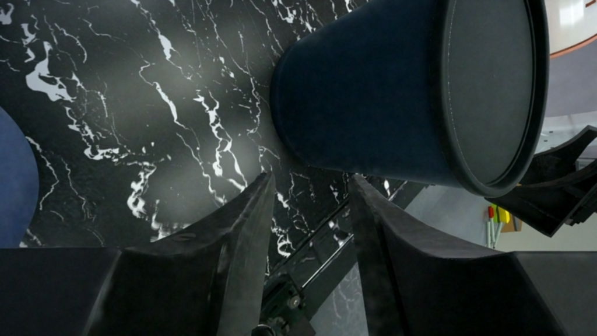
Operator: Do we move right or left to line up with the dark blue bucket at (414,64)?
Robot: It's right for the dark blue bucket at (414,64).
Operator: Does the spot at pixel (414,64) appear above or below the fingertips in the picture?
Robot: The spot at pixel (414,64) appears above the fingertips in the picture.
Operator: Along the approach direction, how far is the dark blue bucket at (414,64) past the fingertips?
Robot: 11.2 cm from the fingertips.
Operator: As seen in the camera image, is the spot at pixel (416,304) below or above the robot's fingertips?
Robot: The spot at pixel (416,304) appears below the robot's fingertips in the camera image.
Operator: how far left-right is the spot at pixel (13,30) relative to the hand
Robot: Something like 27.6 cm to the left.
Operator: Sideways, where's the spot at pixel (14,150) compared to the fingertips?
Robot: Roughly 18.4 cm to the left.
